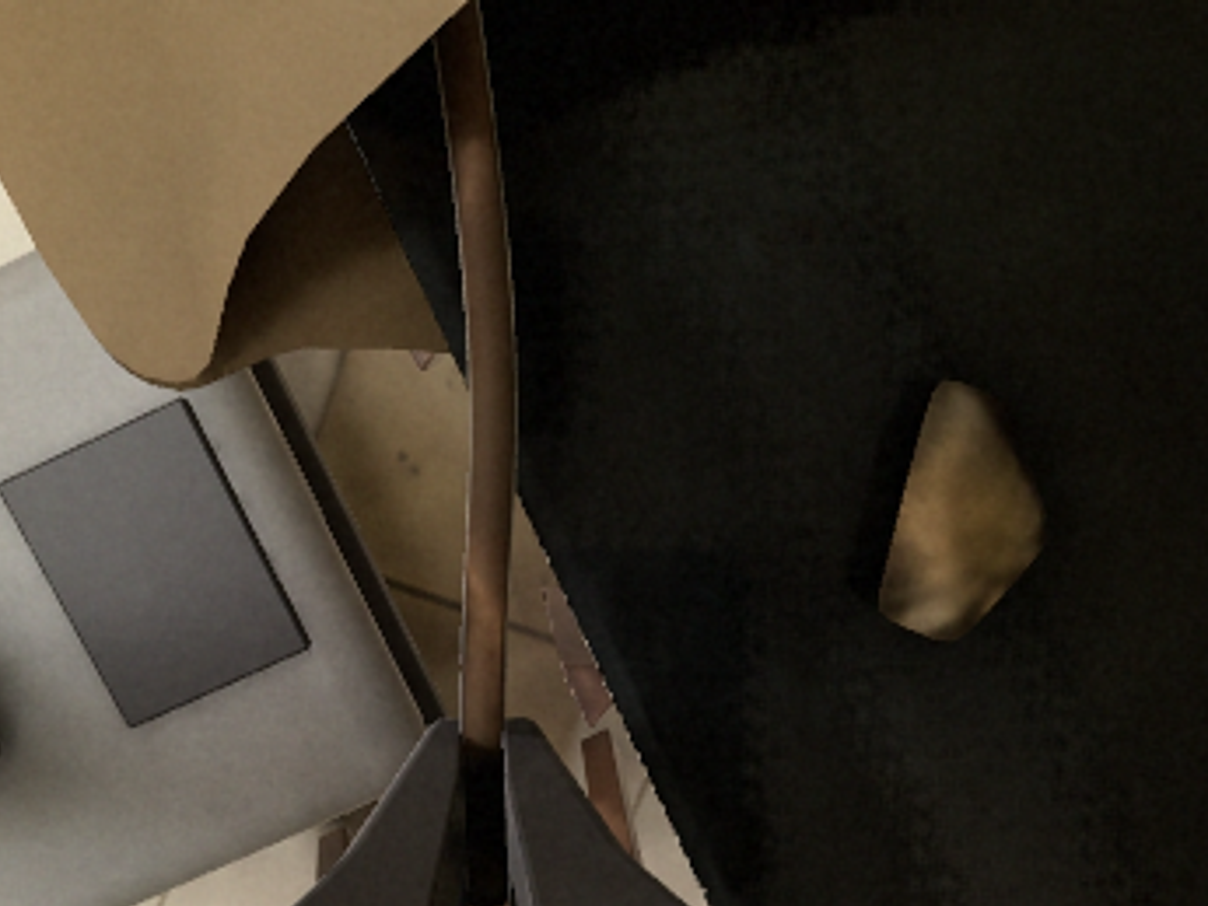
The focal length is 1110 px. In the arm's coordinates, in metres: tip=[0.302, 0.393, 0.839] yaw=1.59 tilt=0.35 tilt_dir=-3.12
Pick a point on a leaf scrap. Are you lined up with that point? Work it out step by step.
Leaf scrap: pixel (961, 529)
Where the gripper would land: (483, 396)
Error right in the picture: about 0.048 m
Error up in the picture: about 0.024 m, ignoring height (the point only appears below the landing spot because of the viewpoint)
Picture right, in the arm's axes = (cos(yaw), sin(yaw)) = (cos(1.59), sin(1.59)) = (-0.019, 1.000)
Picture up, in the arm's axes = (-sin(yaw), cos(yaw)) = (-1.000, -0.019)
Move = error right * picture right + error up * picture up = 0.048 * (-0.019, 1.000) + 0.024 * (-1.000, -0.019) = (-0.025, 0.048) m
New position = tip + move = (0.302, 0.393) + (-0.025, 0.048) = (0.277, 0.441) m
Length of the move = sqrt((-0.025)^2 + 0.048^2) = 0.054 m
Lined up (within 0.02 m)? 0.054 >= 0.02, so no
